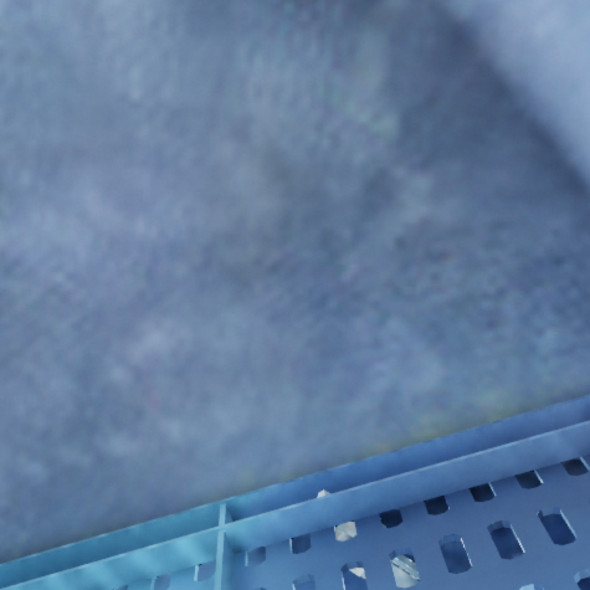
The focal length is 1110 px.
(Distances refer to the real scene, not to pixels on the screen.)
A straight line from the spot at pixel [506, 523] to the spot at pixel [70, 571] would be 17.9 centimeters long.
Of the spot at pixel [107, 553] and the spot at pixel [506, 523], the camera is farther from the spot at pixel [107, 553].
A string stretched from the spot at pixel [107, 553] to the spot at pixel [558, 502] would measure 19.6 centimeters.
The estimated depth of the spot at pixel [555, 573] from the camera is 36.9 centimeters.
The spot at pixel [271, 565] lies at roughly 43.5 centimeters from the camera.
The distance between the lens and the spot at pixel [558, 502] is 41.7 centimeters.
The 3D distance between the spot at pixel [271, 565] and the spot at pixel [552, 447] comes to 12.2 centimeters.
